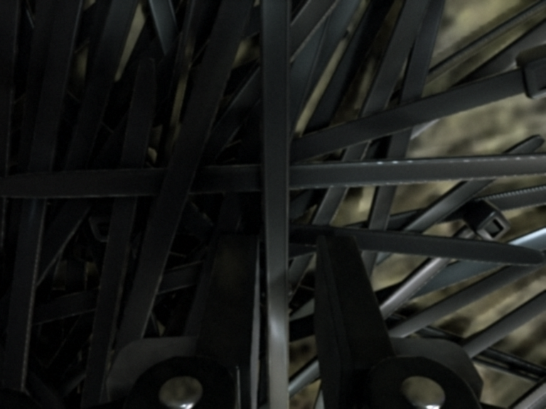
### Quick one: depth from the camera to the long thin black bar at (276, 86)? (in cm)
7.7

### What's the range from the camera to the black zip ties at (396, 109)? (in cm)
8.8

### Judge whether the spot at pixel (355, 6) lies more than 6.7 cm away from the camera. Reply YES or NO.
YES.

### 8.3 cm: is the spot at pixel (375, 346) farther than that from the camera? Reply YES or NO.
NO.

